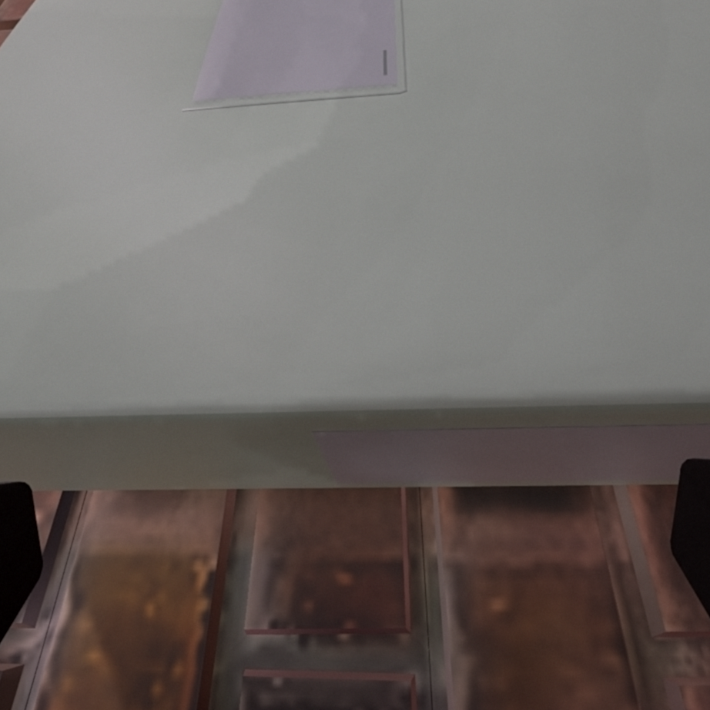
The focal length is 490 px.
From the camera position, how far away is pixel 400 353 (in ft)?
0.280

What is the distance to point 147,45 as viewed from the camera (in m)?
0.141

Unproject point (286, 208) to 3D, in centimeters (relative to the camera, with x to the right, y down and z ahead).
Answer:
(-1.4, -3.1, 10.3)

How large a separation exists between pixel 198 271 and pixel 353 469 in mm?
54

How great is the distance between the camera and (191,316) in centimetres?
9.3

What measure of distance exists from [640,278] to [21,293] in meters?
0.120

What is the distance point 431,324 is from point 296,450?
0.126 ft

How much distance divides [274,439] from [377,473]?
2.9cm

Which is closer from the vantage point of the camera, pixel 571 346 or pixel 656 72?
pixel 571 346

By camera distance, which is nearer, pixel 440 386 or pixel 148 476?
pixel 440 386

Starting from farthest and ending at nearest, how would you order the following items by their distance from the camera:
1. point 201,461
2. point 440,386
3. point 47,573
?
point 47,573 > point 201,461 > point 440,386

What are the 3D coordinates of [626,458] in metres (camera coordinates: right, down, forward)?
(0.056, 0.021, 0.100)

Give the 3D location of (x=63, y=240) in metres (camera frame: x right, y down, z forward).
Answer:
(-0.063, -0.025, 0.106)

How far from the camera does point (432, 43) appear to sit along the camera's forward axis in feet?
0.414

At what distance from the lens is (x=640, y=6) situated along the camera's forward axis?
0.126 metres

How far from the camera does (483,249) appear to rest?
9.3 centimetres

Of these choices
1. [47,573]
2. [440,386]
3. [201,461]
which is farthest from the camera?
[47,573]

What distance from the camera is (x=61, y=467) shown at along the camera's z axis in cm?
11.5

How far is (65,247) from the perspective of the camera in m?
0.105

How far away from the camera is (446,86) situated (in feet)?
0.383

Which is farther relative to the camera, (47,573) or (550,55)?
(47,573)

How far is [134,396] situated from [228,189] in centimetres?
5.0

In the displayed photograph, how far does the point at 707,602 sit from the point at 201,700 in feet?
0.443
